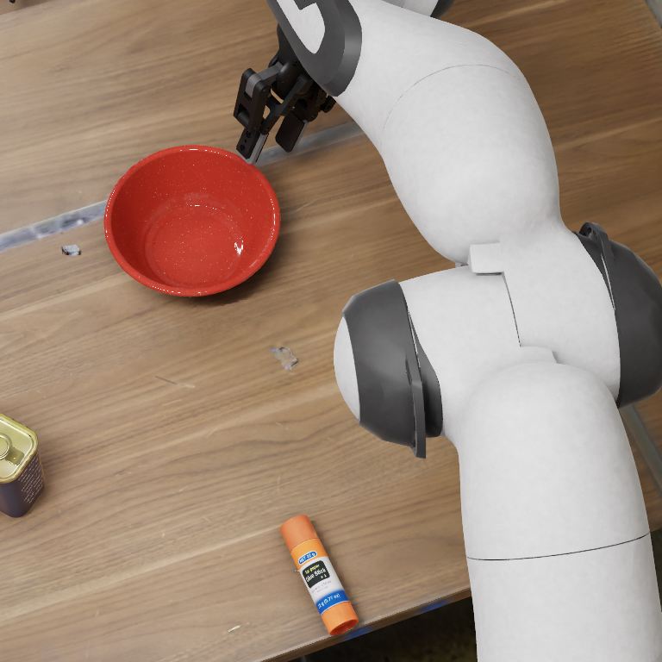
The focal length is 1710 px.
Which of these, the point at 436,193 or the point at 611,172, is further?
the point at 611,172

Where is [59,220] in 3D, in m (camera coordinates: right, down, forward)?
(-0.259, -0.106, 1.640)

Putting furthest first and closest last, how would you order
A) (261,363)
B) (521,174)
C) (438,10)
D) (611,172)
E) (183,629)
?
(611,172) → (261,363) → (183,629) → (438,10) → (521,174)

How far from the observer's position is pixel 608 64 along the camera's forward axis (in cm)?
175.0

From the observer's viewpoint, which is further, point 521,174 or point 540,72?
point 540,72

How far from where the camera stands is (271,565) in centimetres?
148.0

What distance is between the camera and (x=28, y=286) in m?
1.604

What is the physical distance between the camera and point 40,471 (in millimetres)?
1472

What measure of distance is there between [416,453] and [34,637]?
512 millimetres

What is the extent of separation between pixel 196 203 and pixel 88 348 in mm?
182

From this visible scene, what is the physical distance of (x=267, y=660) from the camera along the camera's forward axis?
144.1 cm

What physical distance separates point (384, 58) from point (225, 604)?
0.533 m

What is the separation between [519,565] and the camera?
0.982 meters

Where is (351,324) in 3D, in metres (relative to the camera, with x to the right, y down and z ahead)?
(0.013, -0.004, 1.078)

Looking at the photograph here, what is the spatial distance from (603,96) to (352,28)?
621 millimetres

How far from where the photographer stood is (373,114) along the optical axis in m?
1.161

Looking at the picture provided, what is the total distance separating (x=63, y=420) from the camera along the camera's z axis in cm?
153.9
